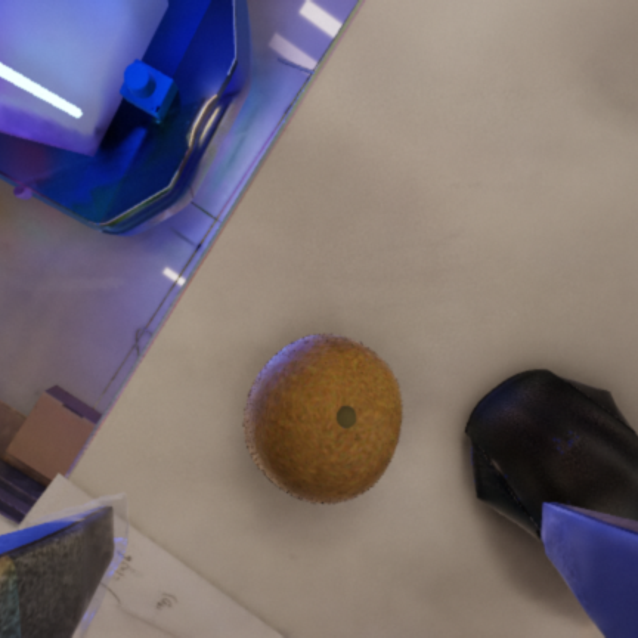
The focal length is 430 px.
wrist camera vertical offset from the gripper's centerline to the brown kiwi Up: 1.2 centimeters.
Can you tell me how I should move the hand, sideways, vertically and forward or back, to get to the surface at [350, 386]? Right: 0.9 centimeters, then up: 2.1 centimeters, then forward: 3.5 centimeters.
Is the brown kiwi beyond where the jaws end up after a 6.1 centimeters advance along their pointing direction? (yes/no) No.
